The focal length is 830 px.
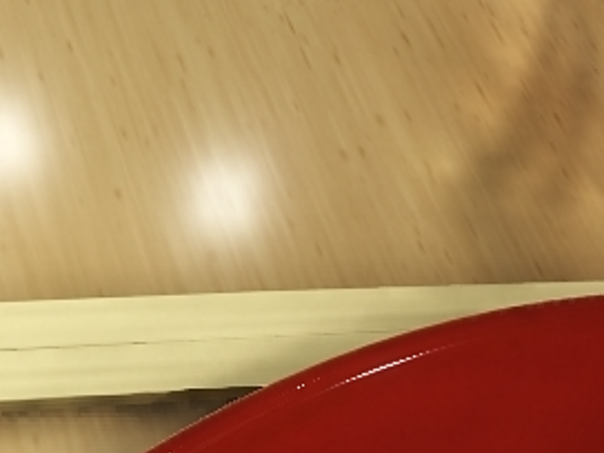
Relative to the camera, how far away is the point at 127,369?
102mm

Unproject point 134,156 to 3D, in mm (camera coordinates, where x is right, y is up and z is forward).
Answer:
(-26, 10, 126)

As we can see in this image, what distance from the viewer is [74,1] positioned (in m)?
0.139

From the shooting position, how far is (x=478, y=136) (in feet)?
0.480

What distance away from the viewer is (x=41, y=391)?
0.097 metres

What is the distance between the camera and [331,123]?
14.0 cm

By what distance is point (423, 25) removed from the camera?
157 mm

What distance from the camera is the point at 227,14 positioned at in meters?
0.146

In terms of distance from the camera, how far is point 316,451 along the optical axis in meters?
0.084

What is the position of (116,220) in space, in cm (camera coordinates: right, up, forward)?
(-2.7, 0.1, 11.9)

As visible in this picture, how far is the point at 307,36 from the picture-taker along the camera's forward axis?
0.487 ft
